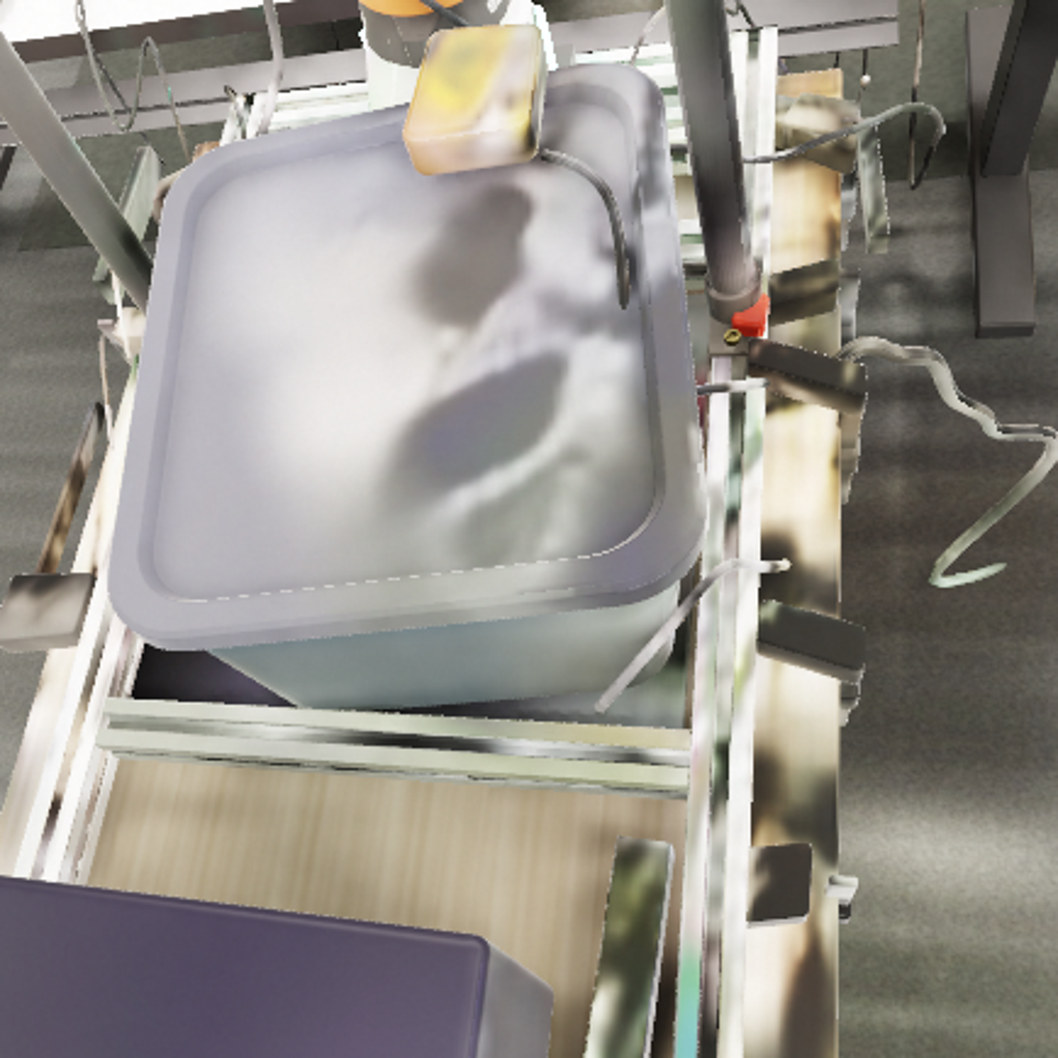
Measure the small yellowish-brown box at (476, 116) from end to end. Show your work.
Physical size ≈ 9.0 cm
Edge pixels: (468, 27), (481, 168)
Apparent size = √((481 - 468)² + (168 - 27)²) = 142 px
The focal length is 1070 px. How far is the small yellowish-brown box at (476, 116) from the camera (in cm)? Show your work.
Distance from the camera = focal length · physical size / apparent size = 1070 · 9.0 / 142 = 67.8 cm
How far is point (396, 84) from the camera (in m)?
0.817
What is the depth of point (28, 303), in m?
2.027
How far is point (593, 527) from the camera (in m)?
0.563
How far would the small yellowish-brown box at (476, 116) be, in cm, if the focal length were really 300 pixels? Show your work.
Distance from the camera = focal length · physical size / apparent size = 300 · 9.0 / 142 = 19.0 cm
